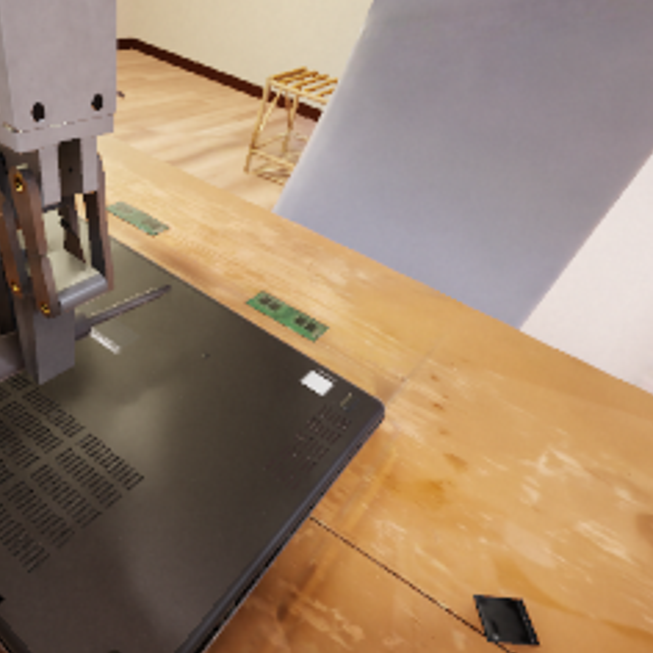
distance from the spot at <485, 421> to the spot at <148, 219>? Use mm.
approx. 361 millimeters
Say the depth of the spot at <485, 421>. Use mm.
approx. 395 millimeters
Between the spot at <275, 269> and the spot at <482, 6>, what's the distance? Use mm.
approx. 419 millimeters
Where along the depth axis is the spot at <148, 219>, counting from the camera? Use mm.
approx. 482 millimeters
